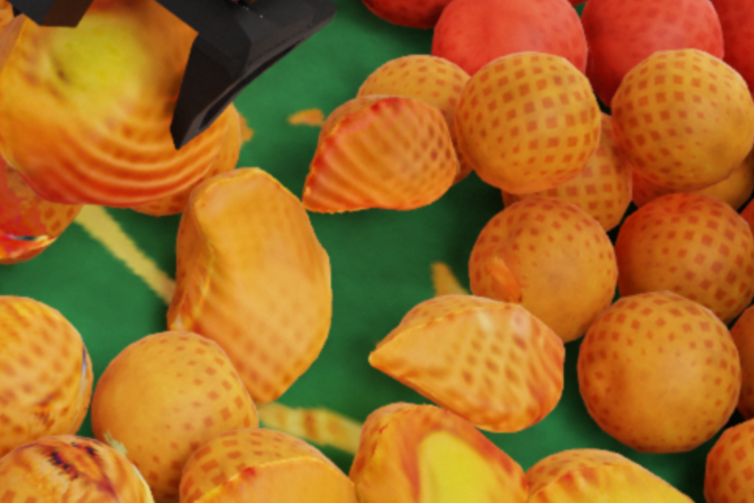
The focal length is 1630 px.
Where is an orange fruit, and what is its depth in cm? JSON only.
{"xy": [423, 164], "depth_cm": 72.9}
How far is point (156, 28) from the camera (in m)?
0.597
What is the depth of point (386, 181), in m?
0.727
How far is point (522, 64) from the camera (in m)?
0.741
